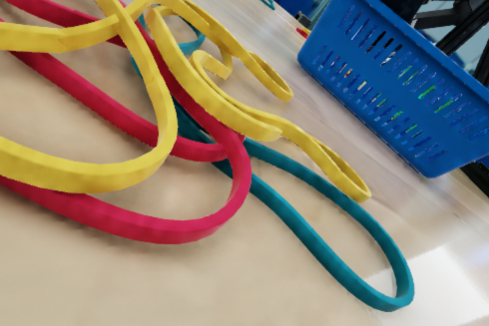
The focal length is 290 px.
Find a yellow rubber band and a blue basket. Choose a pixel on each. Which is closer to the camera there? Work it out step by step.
Yellow rubber band: pixel (234, 109), depth ≈ 5.4 cm
Blue basket: pixel (442, 138), depth ≈ 18.6 cm
Compare the depths: 5.4 < 18.6
Closer to the camera: yellow rubber band
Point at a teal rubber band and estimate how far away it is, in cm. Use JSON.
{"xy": [374, 229], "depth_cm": 8.3}
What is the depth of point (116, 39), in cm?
6.1
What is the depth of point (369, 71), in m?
0.194
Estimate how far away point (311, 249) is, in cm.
6.2
